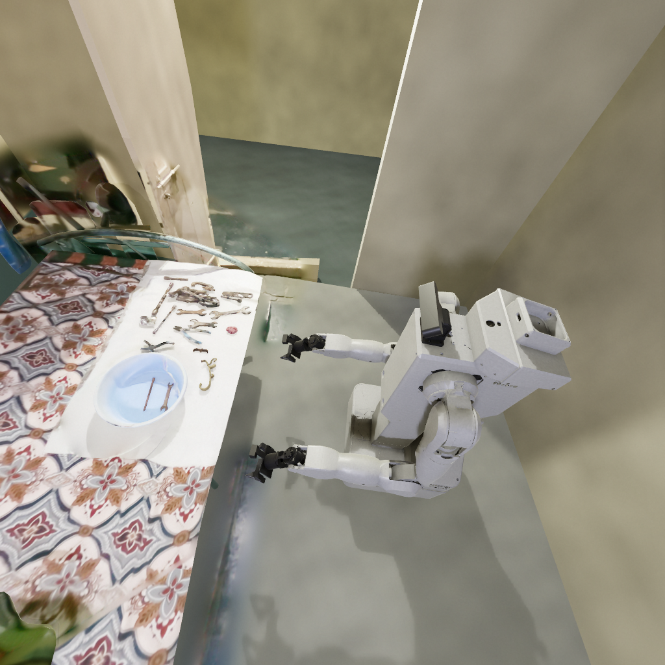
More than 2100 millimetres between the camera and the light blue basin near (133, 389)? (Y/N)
N
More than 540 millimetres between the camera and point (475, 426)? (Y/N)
Y
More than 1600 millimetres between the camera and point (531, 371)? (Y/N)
N
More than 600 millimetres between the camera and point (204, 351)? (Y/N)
Y
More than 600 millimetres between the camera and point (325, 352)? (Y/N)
Y
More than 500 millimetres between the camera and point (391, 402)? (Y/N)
Y
